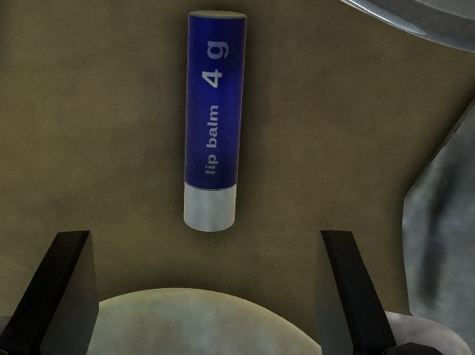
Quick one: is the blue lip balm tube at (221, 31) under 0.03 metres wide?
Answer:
Yes
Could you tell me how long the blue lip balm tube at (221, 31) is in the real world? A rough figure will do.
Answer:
0.05 metres
